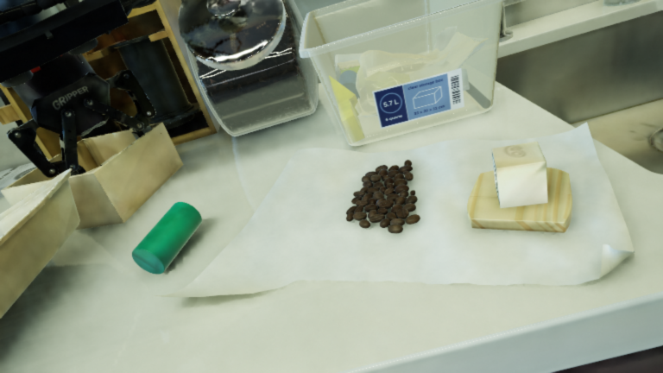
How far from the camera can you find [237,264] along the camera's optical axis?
323 mm

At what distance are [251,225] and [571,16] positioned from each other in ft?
2.013

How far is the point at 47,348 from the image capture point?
30.2 centimetres

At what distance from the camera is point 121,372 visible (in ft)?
0.855

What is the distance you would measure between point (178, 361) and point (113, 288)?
0.126 meters

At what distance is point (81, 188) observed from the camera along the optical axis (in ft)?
1.427

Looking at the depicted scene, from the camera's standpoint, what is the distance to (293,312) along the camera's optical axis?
0.867 ft

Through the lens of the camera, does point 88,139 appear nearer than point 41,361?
No

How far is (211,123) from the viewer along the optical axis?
633mm

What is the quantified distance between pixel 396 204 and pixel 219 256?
5.72 inches

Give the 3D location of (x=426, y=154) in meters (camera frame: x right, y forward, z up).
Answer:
(0.088, 0.392, 0.030)

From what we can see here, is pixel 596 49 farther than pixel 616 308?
Yes

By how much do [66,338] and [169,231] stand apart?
0.335 ft

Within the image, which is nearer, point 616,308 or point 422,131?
point 616,308

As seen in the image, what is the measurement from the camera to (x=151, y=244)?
1.096 ft

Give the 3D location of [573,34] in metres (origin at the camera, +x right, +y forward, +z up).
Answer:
(0.365, 0.637, 0.228)

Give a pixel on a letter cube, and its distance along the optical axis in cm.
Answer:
[521,164], 26.2 cm

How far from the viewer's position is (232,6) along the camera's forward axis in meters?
0.475

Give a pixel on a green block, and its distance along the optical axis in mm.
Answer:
(155, 253), 331 mm
